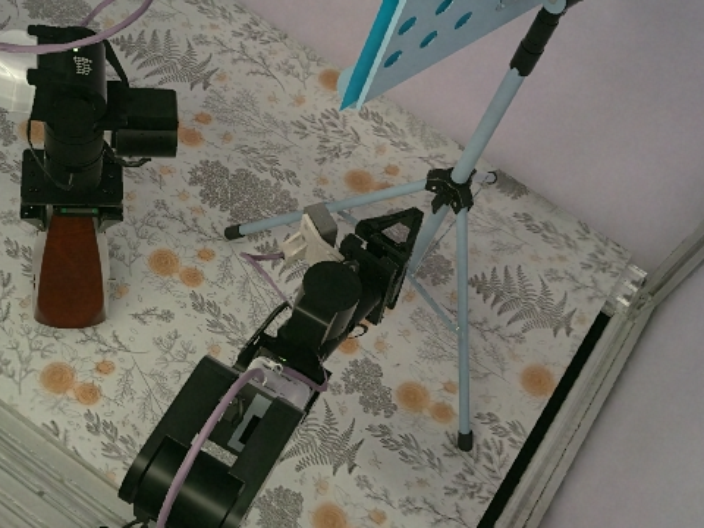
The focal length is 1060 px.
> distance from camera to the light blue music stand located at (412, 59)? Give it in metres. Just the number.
0.94
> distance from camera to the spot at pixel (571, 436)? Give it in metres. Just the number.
1.38
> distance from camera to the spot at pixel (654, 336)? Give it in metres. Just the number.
1.42
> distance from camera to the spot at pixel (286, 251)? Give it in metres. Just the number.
1.14
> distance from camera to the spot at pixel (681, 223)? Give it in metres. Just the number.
1.43
